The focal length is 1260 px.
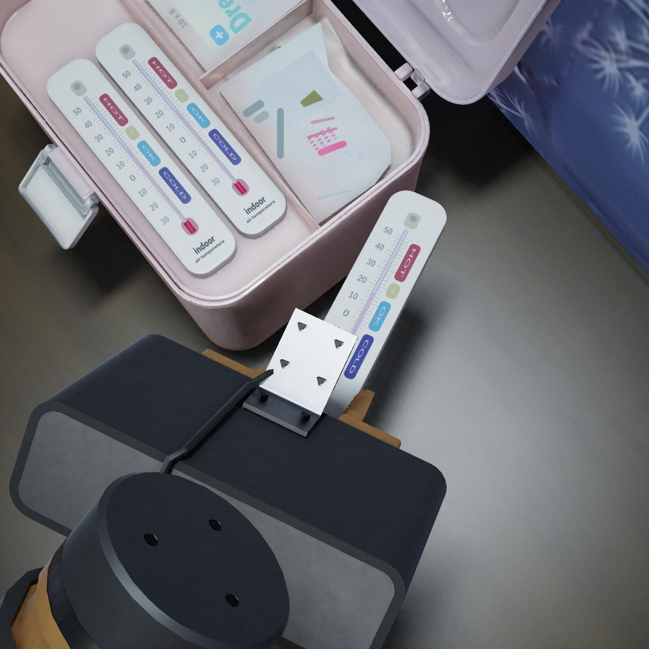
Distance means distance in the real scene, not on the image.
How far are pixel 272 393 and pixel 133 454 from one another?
0.254 feet

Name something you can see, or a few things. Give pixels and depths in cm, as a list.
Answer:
- white packet (329, 163): 67.0 cm
- white thermometer (260, 205): 66.7 cm

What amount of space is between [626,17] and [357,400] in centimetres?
24.4

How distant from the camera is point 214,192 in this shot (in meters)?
0.669

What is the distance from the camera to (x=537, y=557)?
0.734 meters

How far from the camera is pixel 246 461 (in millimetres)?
446

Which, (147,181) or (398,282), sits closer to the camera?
(398,282)

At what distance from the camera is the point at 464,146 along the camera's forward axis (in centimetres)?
79.7

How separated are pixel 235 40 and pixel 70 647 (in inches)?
18.59

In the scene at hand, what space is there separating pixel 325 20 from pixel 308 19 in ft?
0.045

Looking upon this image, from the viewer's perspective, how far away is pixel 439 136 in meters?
0.799

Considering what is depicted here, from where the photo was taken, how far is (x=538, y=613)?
726 mm

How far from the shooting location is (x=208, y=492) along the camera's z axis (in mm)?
302

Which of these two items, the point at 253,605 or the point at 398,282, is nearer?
the point at 253,605

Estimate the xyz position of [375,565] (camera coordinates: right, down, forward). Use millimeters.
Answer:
(17, 80, 420)

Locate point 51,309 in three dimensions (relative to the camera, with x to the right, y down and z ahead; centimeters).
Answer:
(-16.8, -0.9, 78.0)

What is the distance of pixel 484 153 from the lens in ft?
2.609

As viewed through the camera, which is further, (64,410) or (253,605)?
(64,410)
